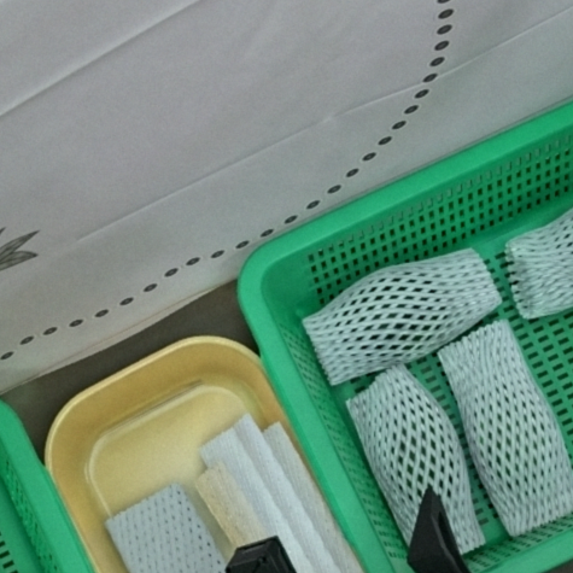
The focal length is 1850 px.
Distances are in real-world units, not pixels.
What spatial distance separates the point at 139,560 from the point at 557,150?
39.6cm

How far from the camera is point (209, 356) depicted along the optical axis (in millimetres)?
1259

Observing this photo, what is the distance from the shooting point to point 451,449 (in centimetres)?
122.9

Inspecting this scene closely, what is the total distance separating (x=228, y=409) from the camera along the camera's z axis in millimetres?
1286

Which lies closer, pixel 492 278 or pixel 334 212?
pixel 334 212

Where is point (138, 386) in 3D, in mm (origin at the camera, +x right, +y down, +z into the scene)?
(-101, 68, 1257)

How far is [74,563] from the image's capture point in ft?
3.799

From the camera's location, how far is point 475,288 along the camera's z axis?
49.52 inches

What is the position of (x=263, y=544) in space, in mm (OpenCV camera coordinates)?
(-12, 131, 937)

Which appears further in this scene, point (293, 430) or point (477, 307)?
point (477, 307)

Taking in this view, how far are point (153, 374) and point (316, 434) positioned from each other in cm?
13.8

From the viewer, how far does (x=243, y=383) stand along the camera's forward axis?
4.208 ft

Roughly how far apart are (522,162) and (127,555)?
377 mm

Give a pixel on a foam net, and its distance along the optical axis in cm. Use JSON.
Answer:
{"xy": [240, 528], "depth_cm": 122.5}

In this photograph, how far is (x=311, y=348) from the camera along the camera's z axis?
4.246 feet

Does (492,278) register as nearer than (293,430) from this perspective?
No

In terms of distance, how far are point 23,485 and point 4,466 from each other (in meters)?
0.057

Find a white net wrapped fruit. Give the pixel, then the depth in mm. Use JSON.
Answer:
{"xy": [569, 267], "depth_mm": 1246}

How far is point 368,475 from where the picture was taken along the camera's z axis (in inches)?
49.73
